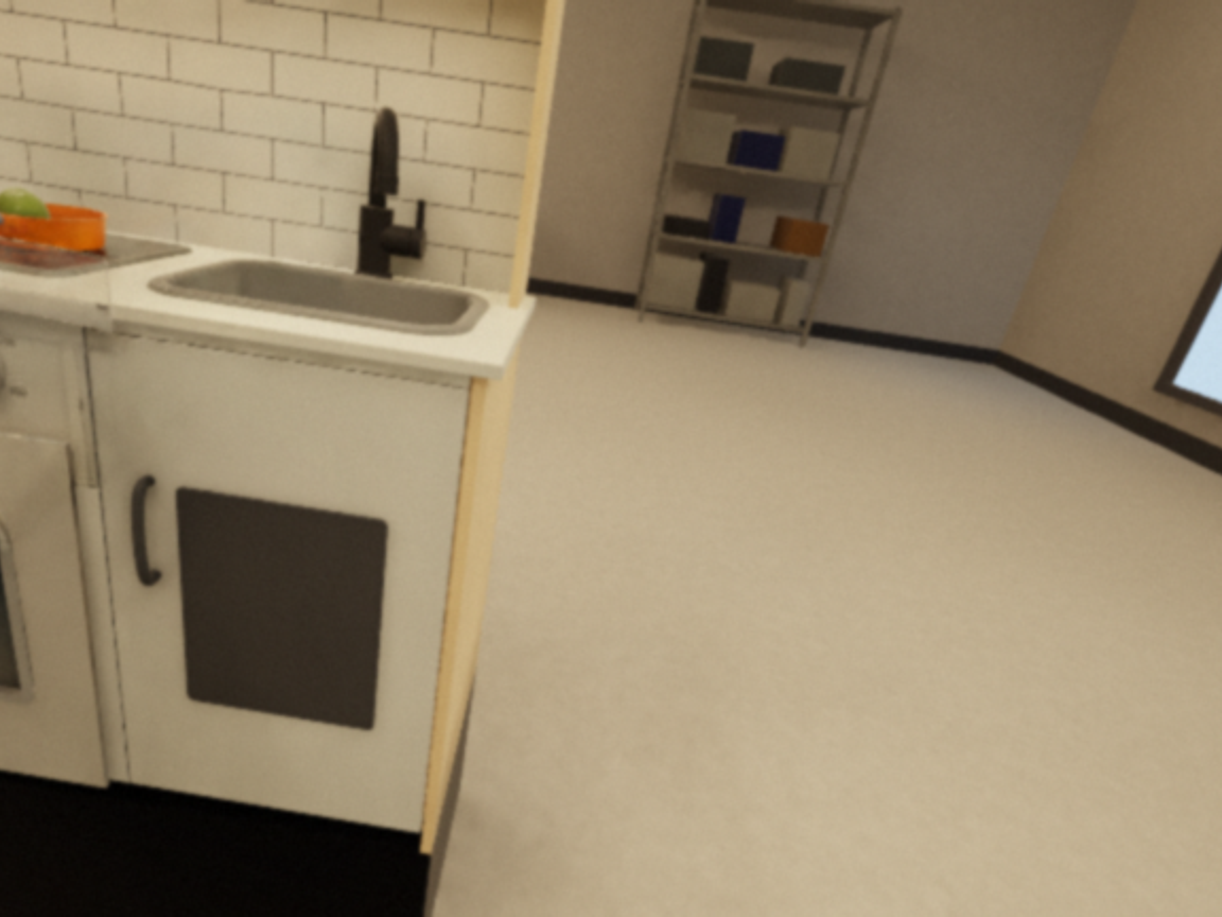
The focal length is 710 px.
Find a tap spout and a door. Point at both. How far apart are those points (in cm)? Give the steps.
Tap spout: pixel (387, 158), depth ≈ 56.4 cm
Door: pixel (287, 697), depth ≈ 58.2 cm
Offset across the image ≈ 44.0 cm
Depth offset = 58.2 − 56.4 = 1.8 cm
Total distance = √(offset across the image² + depth offset²) = √(44.0² + 1.8²) = 44.0 cm
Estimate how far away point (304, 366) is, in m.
0.48
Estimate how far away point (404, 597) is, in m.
0.54
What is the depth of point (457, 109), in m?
0.66
